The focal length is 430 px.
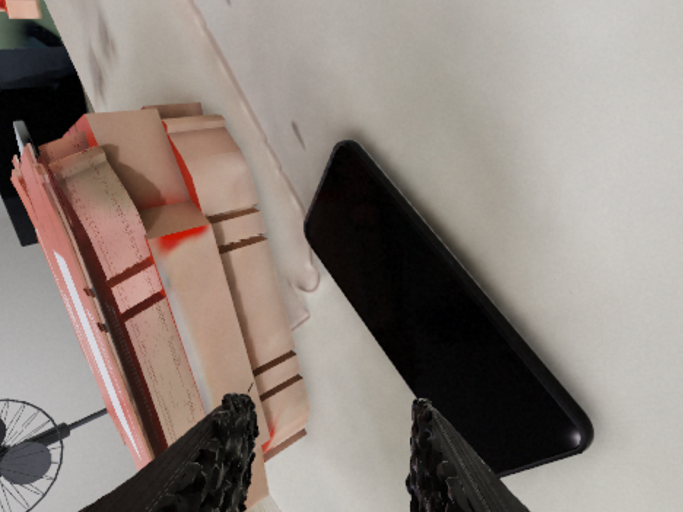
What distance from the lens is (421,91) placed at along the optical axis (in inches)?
6.76

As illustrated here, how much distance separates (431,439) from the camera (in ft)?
0.242

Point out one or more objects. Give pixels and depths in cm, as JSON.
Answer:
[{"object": "flattened box", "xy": [136, 425], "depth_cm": 25.0}, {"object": "black phone", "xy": [482, 352], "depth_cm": 17.7}]

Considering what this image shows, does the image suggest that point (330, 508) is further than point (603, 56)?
Yes

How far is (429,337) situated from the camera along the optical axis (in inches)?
7.87

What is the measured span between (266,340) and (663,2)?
0.916 ft

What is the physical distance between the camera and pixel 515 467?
0.182 meters

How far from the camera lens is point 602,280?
0.457 feet

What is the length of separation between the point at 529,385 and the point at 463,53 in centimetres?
12.4

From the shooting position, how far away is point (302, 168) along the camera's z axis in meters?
0.253

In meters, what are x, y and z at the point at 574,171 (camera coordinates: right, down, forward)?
(0.072, -0.026, 0.136)

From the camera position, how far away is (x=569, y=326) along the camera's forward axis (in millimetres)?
152

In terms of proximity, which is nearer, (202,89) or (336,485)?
(202,89)

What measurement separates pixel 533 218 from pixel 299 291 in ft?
0.600

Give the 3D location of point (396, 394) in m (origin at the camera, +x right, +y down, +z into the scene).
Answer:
(0.031, 0.080, 0.249)

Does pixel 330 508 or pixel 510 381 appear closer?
pixel 510 381

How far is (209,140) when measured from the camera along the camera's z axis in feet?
0.979

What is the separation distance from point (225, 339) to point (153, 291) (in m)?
0.057
